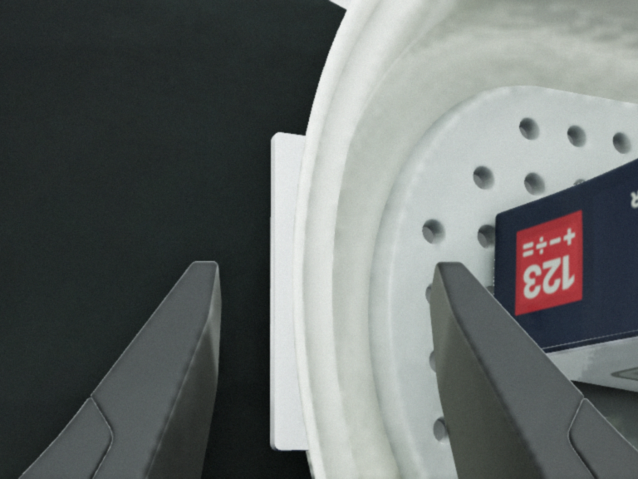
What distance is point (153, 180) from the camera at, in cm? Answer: 16.9 centimeters
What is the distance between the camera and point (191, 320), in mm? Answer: 107 millimeters
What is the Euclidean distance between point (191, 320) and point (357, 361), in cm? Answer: 7.5 centimeters
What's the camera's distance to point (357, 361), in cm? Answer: 17.5 centimeters
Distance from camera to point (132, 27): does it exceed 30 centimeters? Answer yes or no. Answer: No
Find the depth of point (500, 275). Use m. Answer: 0.184 meters
